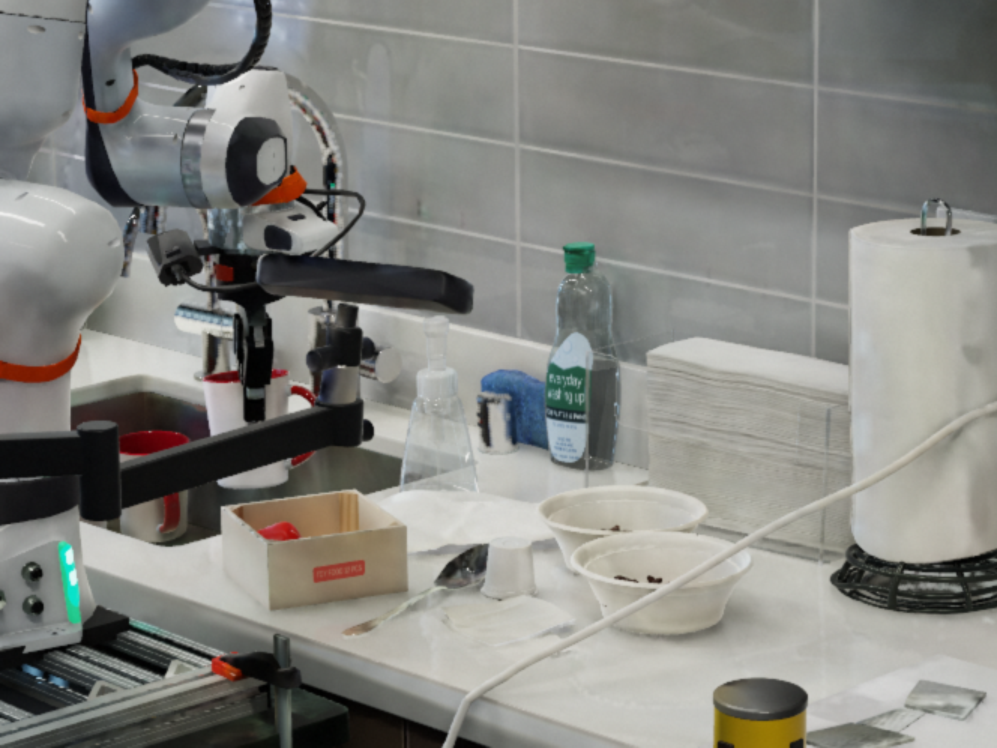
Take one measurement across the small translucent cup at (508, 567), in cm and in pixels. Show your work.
Actual size ≈ 4.2 cm
Edge pixels: (486, 567), (534, 567)
Size in pixels = 534 - 486 = 48 px
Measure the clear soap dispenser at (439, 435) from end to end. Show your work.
Actual size ≈ 9.1 cm
Edge pixels: (439, 399), (439, 492)
Size in pixels = 492 - 399 = 93 px
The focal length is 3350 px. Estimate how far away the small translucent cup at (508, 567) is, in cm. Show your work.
Depth = focal length * actual size / size in pixels = 3350 * 4.2 / 48 = 293.1 cm
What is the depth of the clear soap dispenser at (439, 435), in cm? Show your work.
Depth = focal length * actual size / size in pixels = 3350 * 9.1 / 93 = 327.8 cm
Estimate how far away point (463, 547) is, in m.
3.096
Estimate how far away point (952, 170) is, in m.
3.054
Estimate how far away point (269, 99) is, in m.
3.237
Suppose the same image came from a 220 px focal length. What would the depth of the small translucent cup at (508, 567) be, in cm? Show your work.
Depth = focal length * actual size / size in pixels = 220 * 4.2 / 48 = 19.2 cm
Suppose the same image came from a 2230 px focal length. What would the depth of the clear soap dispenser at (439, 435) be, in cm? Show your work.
Depth = focal length * actual size / size in pixels = 2230 * 9.1 / 93 = 218.2 cm
